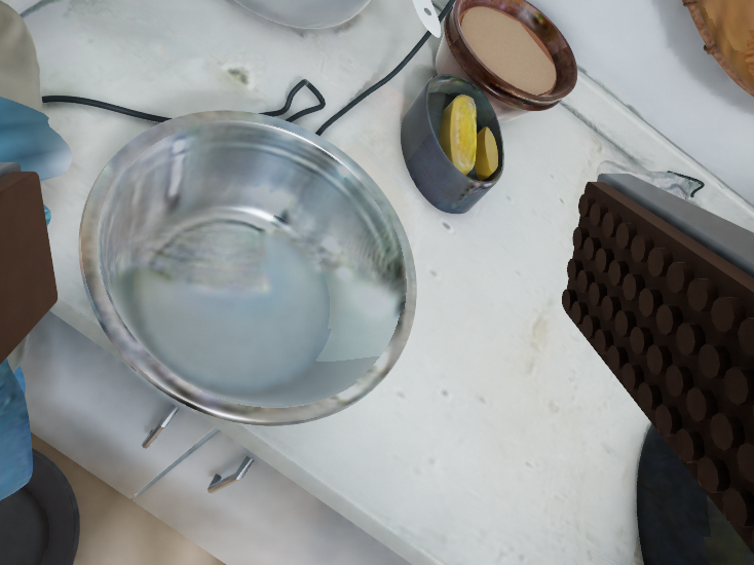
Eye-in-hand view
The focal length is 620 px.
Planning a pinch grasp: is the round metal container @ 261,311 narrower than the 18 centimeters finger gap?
Nope.

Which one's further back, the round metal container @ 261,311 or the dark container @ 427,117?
dark container

